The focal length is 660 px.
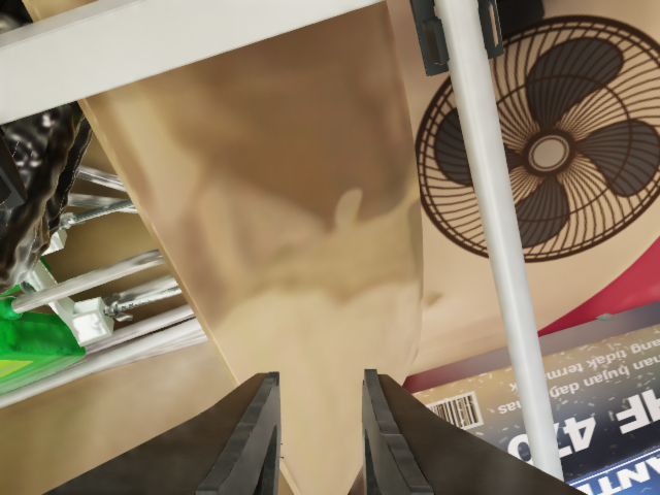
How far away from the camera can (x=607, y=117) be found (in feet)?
1.001

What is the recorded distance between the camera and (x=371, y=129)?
22.1 cm

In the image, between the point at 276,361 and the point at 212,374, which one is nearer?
the point at 276,361

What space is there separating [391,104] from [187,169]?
84mm

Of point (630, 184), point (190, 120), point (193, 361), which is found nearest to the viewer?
point (190, 120)

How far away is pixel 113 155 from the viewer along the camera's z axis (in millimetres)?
158

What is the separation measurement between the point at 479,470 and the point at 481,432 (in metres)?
0.254

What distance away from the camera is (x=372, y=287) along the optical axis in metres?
0.245

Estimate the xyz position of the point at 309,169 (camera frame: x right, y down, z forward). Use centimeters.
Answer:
(-0.6, -2.4, 20.4)

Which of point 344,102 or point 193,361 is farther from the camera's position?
point 193,361

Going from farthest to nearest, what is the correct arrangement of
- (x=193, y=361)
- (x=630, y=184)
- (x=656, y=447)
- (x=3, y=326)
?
(x=193, y=361) > (x=630, y=184) > (x=3, y=326) > (x=656, y=447)

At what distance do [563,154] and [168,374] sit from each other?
0.760 feet

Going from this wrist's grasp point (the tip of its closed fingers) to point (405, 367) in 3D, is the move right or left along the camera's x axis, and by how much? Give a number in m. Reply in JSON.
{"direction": "right", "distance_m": 0.036}

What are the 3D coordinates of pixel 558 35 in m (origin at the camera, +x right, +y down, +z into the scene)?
(0.098, -0.091, 0.283)

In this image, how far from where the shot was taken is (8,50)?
5.04 inches

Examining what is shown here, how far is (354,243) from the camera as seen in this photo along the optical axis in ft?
0.752

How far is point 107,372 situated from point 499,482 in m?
0.331

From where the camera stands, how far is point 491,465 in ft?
0.268

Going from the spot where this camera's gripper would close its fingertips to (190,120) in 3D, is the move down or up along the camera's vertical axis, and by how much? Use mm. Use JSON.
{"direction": "up", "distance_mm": 64}

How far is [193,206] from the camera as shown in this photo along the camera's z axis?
17.5cm

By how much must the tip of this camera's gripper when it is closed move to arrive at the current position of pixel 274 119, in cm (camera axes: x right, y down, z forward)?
(-1.4, -6.9, 4.9)

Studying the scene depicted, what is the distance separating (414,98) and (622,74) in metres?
0.093

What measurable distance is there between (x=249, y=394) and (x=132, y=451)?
0.033 m

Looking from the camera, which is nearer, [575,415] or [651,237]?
[575,415]

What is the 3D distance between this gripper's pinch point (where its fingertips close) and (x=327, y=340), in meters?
0.089

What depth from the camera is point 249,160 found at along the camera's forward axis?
0.185 meters

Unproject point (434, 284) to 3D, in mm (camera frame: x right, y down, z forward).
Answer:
(57, 20, 357)
